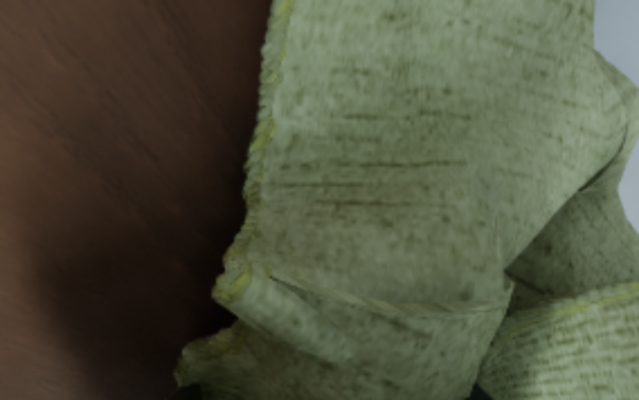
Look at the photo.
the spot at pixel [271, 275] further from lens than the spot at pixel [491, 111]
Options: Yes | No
No
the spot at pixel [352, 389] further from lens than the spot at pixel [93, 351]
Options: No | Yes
No
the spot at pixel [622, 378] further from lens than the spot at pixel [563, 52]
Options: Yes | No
No
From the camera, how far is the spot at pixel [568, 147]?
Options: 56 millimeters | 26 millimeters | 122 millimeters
122 millimeters
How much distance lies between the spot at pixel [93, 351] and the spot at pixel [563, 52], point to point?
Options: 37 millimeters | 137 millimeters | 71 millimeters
137 millimeters
